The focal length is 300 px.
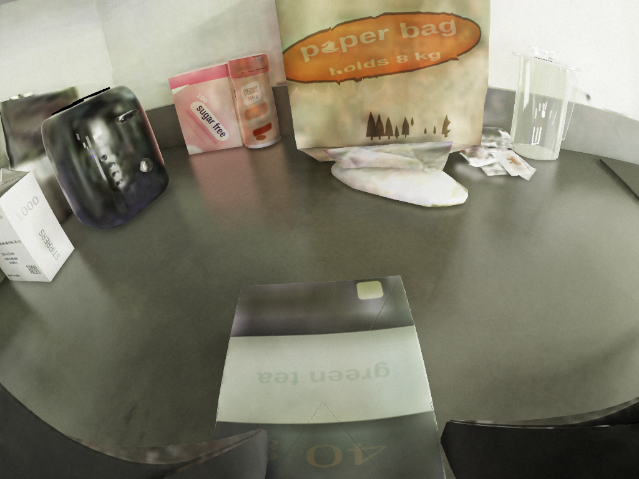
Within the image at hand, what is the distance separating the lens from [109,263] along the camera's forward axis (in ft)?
1.058

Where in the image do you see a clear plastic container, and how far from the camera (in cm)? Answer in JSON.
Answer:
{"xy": [537, 80], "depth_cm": 33.8}

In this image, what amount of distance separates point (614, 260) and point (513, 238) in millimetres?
143

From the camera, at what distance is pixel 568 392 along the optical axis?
152mm

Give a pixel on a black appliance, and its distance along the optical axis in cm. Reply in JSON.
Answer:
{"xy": [97, 178], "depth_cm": 33.0}

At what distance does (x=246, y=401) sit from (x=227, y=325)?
0.146 meters

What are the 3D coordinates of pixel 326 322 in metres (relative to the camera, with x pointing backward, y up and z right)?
(-0.134, -0.037, 0.003)

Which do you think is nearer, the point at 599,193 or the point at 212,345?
the point at 212,345

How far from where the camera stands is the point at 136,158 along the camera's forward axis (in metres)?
0.376

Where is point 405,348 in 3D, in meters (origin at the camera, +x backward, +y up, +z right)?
(-0.120, -0.046, 0.036)

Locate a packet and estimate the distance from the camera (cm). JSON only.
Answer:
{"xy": [517, 169], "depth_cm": 38.4}

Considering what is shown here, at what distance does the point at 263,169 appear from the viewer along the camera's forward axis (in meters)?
0.463

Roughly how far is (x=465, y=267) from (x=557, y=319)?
10.3 cm

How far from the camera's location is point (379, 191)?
0.366 m

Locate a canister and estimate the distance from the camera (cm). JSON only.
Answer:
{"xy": [258, 135], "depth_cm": 52.0}

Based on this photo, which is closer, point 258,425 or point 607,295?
point 258,425

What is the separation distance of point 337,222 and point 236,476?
294mm

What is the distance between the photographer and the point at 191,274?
0.968 ft

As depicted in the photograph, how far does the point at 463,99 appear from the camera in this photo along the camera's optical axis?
324 mm

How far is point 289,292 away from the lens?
15.0 cm

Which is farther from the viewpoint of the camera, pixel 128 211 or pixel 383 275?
pixel 128 211
